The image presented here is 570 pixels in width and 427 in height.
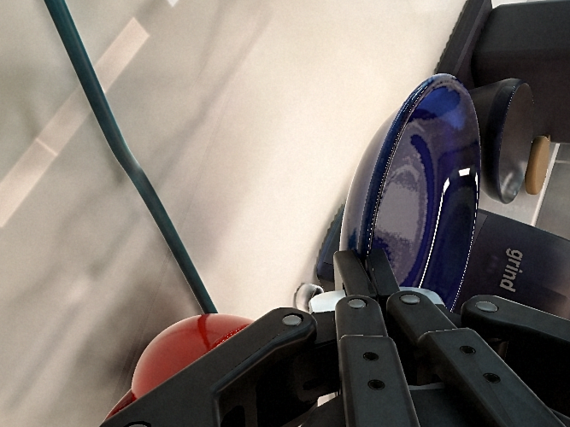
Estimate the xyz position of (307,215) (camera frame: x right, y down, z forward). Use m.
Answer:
(0.018, 0.002, 0.402)

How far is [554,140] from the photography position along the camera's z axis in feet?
2.000

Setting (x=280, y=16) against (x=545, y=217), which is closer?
(x=280, y=16)

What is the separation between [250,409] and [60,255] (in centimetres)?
17.1

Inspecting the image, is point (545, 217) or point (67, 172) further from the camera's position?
point (545, 217)

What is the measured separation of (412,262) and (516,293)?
161mm

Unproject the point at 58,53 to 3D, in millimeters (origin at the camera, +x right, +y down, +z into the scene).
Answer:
(-105, -75, 224)

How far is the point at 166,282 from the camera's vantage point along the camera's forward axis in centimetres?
29.6

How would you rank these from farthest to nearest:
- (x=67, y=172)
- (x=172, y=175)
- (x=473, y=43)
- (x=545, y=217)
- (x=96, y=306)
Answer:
(x=545, y=217) → (x=473, y=43) → (x=172, y=175) → (x=96, y=306) → (x=67, y=172)

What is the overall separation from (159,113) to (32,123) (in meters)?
0.070

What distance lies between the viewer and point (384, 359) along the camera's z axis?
0.317 ft

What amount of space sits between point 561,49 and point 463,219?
1.184 feet

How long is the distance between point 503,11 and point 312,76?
34.7 cm

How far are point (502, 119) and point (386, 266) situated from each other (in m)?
0.364

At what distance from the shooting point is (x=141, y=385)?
253mm

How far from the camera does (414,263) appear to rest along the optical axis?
0.817 feet

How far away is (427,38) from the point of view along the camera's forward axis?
529 mm

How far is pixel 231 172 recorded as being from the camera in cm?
32.5

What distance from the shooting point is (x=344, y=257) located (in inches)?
6.43

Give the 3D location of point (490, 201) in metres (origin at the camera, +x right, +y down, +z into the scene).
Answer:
(0.269, -0.016, 0.633)

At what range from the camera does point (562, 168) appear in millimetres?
633

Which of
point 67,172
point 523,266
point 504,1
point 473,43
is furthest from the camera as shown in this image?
point 504,1

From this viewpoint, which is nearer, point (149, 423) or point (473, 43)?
point (149, 423)
